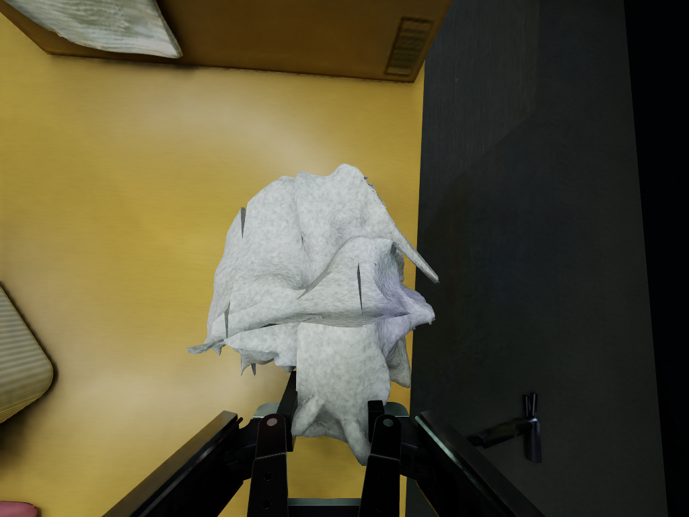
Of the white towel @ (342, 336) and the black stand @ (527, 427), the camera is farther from the black stand.
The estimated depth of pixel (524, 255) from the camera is 1.158 m.
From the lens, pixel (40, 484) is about 0.266 m away.
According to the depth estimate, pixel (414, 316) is 0.160 m from the camera.
